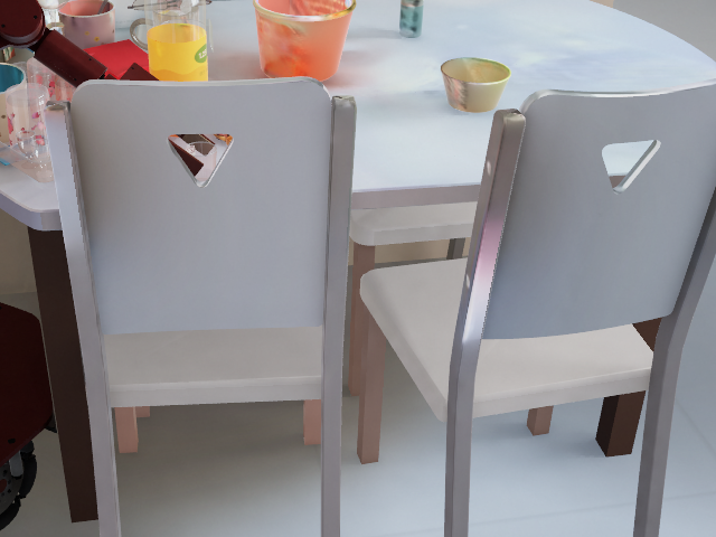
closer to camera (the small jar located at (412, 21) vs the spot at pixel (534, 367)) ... spot at pixel (534, 367)
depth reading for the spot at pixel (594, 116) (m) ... 1.3
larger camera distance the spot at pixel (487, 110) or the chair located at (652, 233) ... spot at pixel (487, 110)
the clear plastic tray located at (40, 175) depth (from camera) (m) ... 1.4
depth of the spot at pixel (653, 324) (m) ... 2.0
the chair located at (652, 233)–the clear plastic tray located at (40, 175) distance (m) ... 0.8
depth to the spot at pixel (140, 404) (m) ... 1.6
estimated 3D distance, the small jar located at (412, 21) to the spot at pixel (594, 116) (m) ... 0.7
